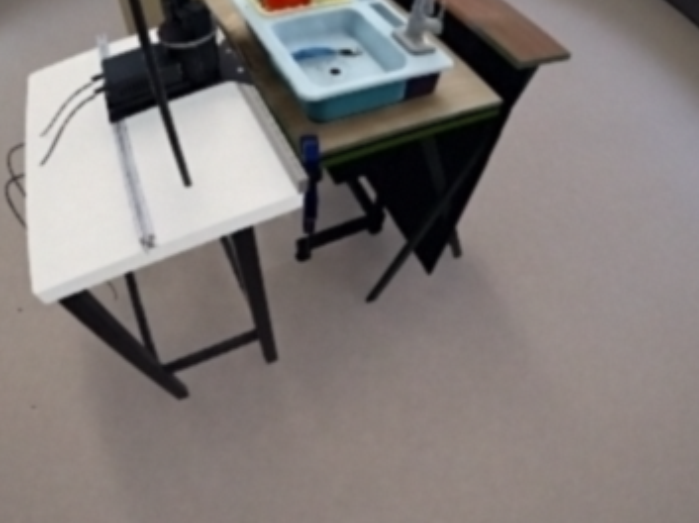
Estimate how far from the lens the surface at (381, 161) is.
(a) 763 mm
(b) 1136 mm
(b) 1136 mm
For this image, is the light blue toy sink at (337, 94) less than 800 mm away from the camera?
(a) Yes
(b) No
(a) Yes
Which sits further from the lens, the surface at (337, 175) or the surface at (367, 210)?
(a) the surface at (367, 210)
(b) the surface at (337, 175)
(a) the surface at (367, 210)
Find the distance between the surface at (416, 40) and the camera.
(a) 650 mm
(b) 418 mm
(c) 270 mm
(a) 650 mm
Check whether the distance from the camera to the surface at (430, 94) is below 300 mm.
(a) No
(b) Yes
(a) No
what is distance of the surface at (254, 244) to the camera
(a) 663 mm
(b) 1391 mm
(a) 663 mm
